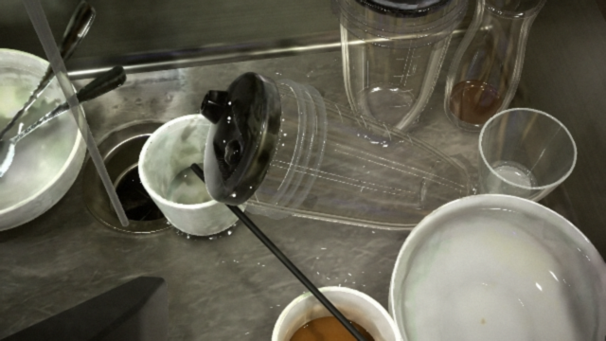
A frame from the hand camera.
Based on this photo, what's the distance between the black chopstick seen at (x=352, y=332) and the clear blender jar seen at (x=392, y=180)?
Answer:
approx. 11.3 cm
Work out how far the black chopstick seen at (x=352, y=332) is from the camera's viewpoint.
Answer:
approx. 47.7 cm
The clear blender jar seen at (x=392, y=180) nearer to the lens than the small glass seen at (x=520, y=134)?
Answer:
yes
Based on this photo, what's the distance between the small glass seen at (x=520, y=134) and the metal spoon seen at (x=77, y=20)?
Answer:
approx. 38.8 cm
